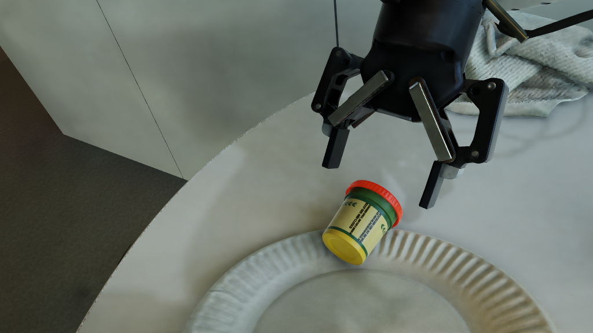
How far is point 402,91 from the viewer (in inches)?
11.55

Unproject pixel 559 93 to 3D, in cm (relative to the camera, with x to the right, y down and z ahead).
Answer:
(30.2, -8.3, 43.0)

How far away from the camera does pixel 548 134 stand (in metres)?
0.394

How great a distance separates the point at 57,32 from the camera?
169.8 cm

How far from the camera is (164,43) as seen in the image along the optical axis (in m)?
1.363

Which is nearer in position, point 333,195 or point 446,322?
point 446,322

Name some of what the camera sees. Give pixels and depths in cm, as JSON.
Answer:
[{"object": "container", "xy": [365, 218], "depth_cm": 29.3}]

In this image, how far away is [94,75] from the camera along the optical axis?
5.868 feet

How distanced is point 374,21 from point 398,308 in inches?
31.42

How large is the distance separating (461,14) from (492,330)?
8.09 inches

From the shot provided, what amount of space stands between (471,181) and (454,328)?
16.6cm

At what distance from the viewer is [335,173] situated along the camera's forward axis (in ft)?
1.291

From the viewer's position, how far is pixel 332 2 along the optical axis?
0.930m

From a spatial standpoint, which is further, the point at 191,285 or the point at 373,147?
the point at 373,147

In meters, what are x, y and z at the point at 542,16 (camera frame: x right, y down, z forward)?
(0.480, -0.293, 0.730)

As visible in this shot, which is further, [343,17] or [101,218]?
[101,218]

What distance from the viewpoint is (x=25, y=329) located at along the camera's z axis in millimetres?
1526

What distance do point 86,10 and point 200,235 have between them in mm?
1498
